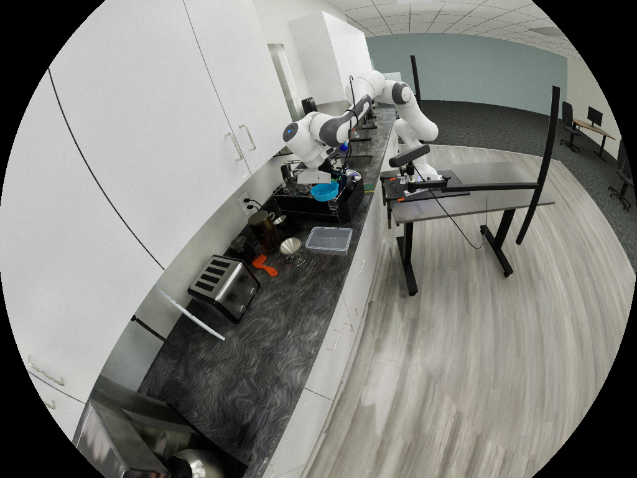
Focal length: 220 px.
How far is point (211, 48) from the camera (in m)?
0.472
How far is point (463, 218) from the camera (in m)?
1.988
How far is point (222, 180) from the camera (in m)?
0.642
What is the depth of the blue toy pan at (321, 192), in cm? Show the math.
Physical size ≈ 10.5 cm
Opposite edges: (313, 195), (338, 186)
Size in the image = √((338 − 313)² + (195 − 186)²) = 27 px
Depth = focal length × physical size ÷ size in the image = 220 × 10.5 ÷ 27 = 85.6 cm
